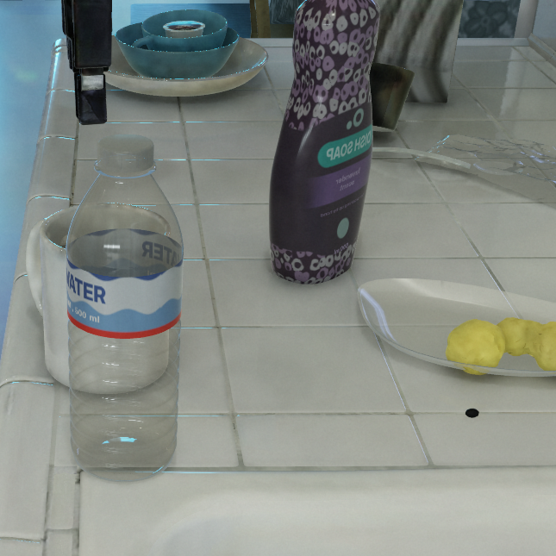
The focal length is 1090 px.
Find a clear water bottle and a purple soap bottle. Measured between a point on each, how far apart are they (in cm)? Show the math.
Clear water bottle: at (120, 382), depth ≈ 58.8 cm
Purple soap bottle: at (304, 158), depth ≈ 78.3 cm
Difference across the image ≈ 20.4 cm
Depth difference = 78.3 - 58.8 = 19.5 cm
Total distance = sqrt(difference across the image^2 + depth difference^2) = sqrt(20.4^2 + 19.5^2) = 28.2 cm
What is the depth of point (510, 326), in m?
0.73
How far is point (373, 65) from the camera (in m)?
1.07
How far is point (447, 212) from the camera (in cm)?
96.0
